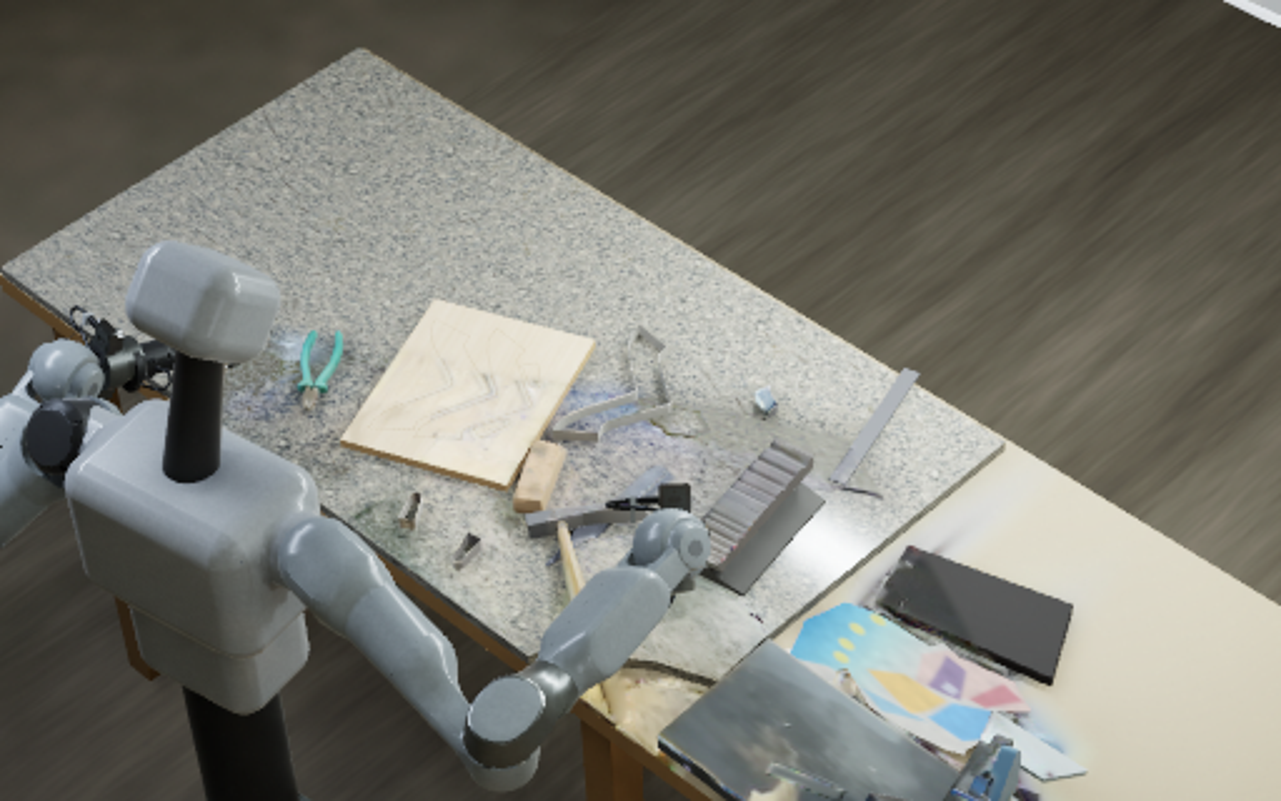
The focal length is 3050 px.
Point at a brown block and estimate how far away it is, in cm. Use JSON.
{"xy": [534, 486], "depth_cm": 437.2}
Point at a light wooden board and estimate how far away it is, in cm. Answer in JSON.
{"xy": [454, 376], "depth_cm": 456.5}
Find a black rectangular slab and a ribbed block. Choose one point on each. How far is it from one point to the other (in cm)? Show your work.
Black rectangular slab: pixel (969, 609), depth ≈ 421.6 cm
Ribbed block: pixel (734, 561), depth ≈ 427.3 cm
Offset across the image ≈ 33.0 cm
Depth offset = 427.3 − 421.6 = 5.7 cm
Straight-line distance = √(offset across the image² + depth offset²) = √(33.0² + 5.7²) = 33.5 cm
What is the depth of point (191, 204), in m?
4.902
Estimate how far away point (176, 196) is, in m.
4.917
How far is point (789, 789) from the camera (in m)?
3.987
